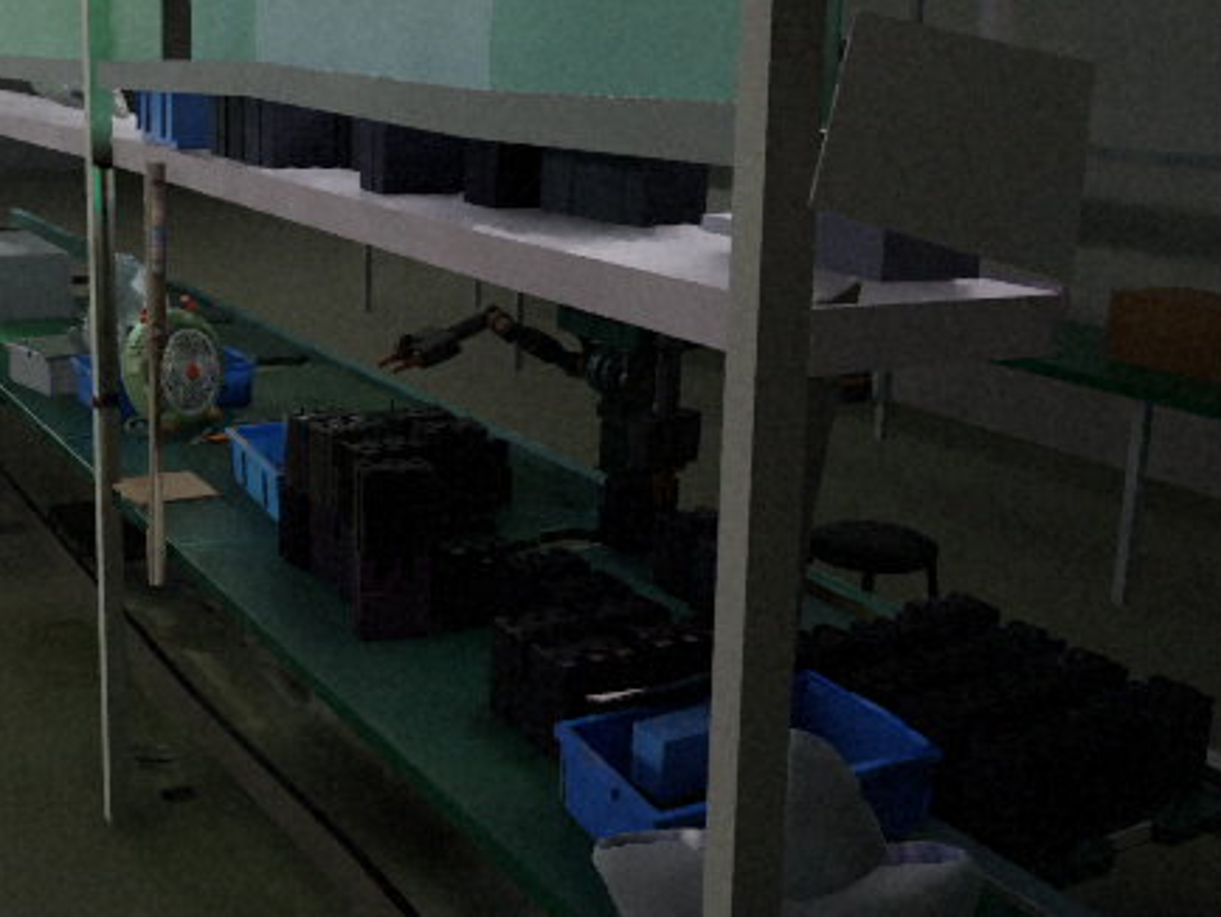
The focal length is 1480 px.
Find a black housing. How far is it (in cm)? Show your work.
Position in the image: (1126, 769)
Endpoints: (1086, 700), (1129, 824)
Size in pixels = √((1129 − 1086)² + (824 − 700)²) = 131 px
True size ≈ 14.8 cm
Distance from the camera = focal length × true size ÷ size in pixels = 1480 × 14.8 ÷ 131 = 167.2 cm
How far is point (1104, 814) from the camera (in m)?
1.730
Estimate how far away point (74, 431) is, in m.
3.294
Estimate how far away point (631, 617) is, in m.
1.989
